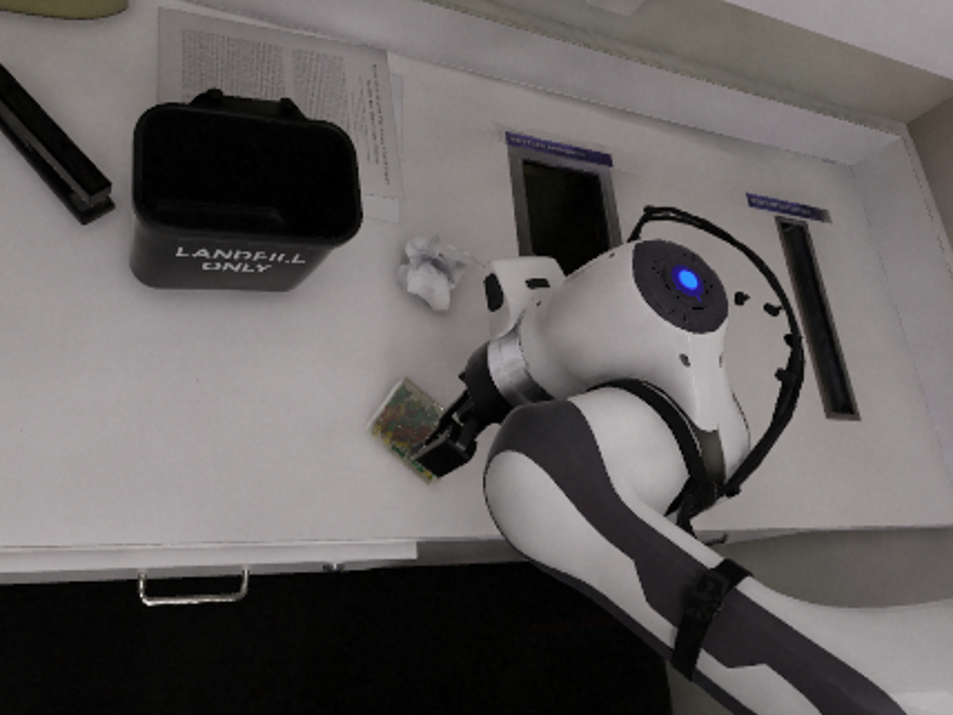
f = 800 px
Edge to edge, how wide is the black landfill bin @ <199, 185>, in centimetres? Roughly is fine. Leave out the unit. 19
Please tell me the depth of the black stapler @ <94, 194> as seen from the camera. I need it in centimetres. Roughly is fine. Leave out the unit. 72
